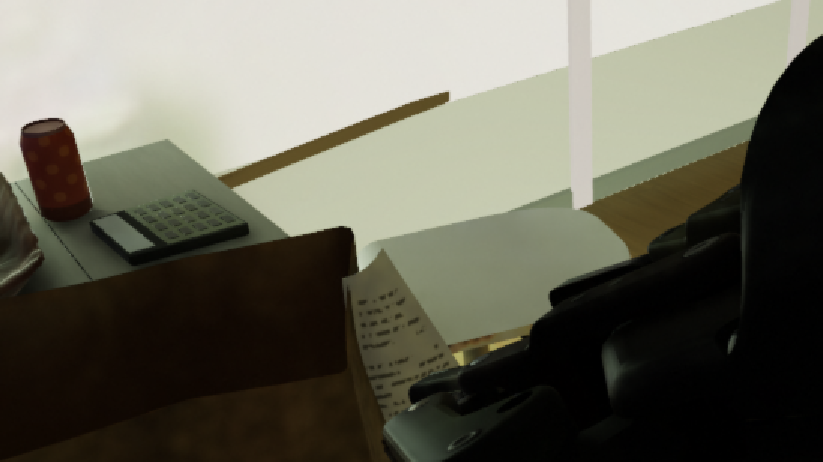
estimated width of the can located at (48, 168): 0.07 m
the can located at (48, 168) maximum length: 0.13 m
